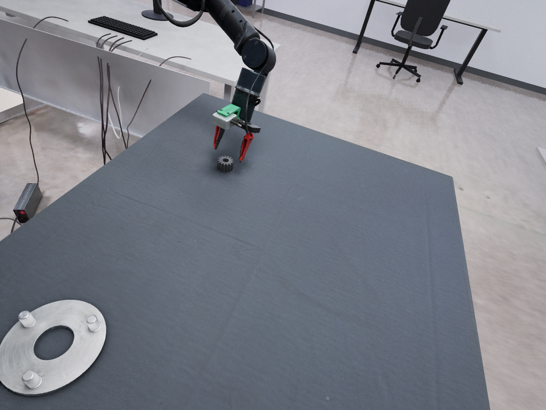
Query: Depth difference? the spot at pixel (23, 61) vs. the silver carrier plate at (35, 381).
a: 1.22 metres
b: 2.32 metres
Result: a: 1.22 metres
Query: If you measured from the camera, would the spot at pixel (191, 98) or the spot at pixel (75, 21) be closer?
a: the spot at pixel (191, 98)
b: the spot at pixel (75, 21)
Result: a: the spot at pixel (191, 98)
Query: Would you say the charger at (28, 198) lies more than 1 metre from where the camera is?
a: No
b: Yes
Result: b: Yes
Query: The keyboard at (126, 27) is how far from the camera?
a: 1.80 metres
b: 1.18 metres
c: 0.78 metres
Result: a: 1.80 metres
Query: What's the distance to the spot at pixel (18, 151) from the camera position?
a: 2.04 metres
b: 3.43 metres
Result: a: 2.04 metres
Query: If I drew a straight line from the spot at pixel (138, 69) to the silver carrier plate at (35, 381), how long would it be?
a: 1.35 metres
b: 1.94 metres
Result: a: 1.35 metres
Query: What is the depth value of the spot at pixel (138, 69)?
a: 0.66 metres
b: 1.43 metres
Result: b: 1.43 metres
Query: Estimate, in the real 3D scene, the distance from the spot at pixel (23, 61) to the charger at (28, 198).
a: 0.47 metres
b: 0.70 metres
Result: b: 0.70 metres
